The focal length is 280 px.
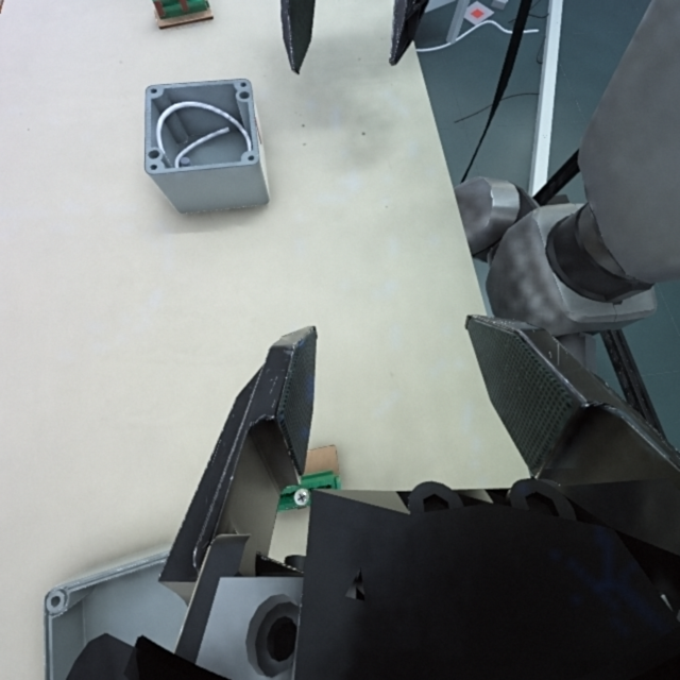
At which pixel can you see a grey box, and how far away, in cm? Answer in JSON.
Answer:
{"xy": [235, 176], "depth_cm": 19.2}

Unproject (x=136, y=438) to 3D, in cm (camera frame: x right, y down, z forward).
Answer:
(-13.0, 6.3, 17.6)

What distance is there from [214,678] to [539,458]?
0.078m

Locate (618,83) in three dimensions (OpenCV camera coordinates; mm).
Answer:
(175, -161, 174)

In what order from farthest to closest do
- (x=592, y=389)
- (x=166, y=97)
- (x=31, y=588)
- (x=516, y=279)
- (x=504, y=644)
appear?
(x=516, y=279), (x=166, y=97), (x=31, y=588), (x=592, y=389), (x=504, y=644)

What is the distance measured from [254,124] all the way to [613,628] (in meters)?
0.257

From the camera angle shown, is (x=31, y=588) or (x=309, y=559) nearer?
(x=309, y=559)

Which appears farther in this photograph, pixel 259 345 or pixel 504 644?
pixel 259 345

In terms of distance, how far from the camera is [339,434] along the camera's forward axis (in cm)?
18.2

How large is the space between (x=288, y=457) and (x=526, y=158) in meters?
1.688

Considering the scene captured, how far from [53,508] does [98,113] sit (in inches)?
12.18

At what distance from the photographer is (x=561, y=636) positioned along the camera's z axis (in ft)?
0.062

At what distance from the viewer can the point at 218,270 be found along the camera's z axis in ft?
0.682

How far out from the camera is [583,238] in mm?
232

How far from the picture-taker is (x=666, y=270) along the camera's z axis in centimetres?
16.6

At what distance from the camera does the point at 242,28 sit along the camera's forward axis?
0.900 ft

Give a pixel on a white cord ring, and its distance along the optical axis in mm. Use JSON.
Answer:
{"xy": [199, 104], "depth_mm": 210}

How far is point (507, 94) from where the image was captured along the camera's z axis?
1348 millimetres

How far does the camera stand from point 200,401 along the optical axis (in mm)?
184
